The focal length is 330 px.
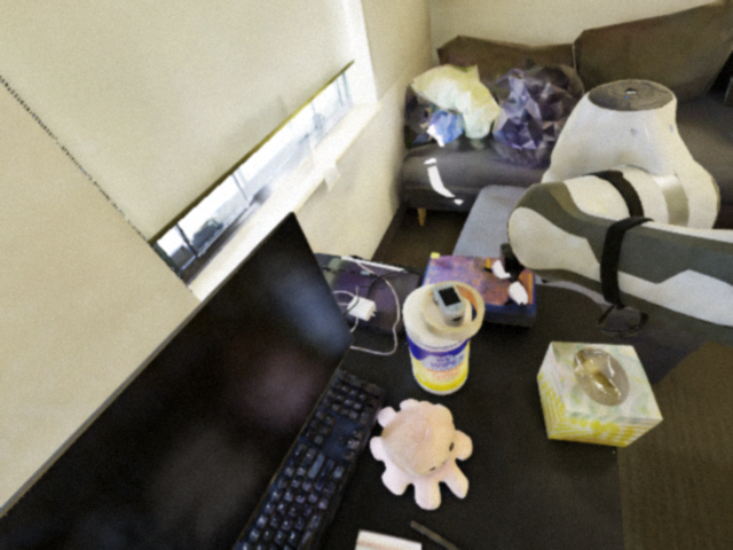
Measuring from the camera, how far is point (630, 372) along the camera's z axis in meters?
0.48

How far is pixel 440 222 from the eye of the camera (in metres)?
2.08

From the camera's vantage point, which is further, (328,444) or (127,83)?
(127,83)

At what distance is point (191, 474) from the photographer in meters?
0.38

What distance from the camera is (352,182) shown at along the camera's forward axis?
4.840 feet

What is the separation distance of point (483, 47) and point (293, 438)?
214.6 cm

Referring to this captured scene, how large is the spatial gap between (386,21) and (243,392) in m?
1.74

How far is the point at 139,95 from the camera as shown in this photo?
68.4 centimetres

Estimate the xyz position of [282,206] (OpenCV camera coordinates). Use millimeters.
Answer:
(-283, -229, 1106)

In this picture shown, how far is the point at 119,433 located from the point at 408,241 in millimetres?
1828

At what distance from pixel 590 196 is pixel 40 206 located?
770 mm

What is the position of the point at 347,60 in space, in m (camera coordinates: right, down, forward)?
(-0.079, -0.898, 1.374)

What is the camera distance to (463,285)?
1.665 ft

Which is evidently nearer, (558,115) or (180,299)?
(180,299)

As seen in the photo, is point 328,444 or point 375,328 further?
point 375,328

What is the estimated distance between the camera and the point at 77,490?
27.9 centimetres

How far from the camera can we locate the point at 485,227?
134.3 centimetres
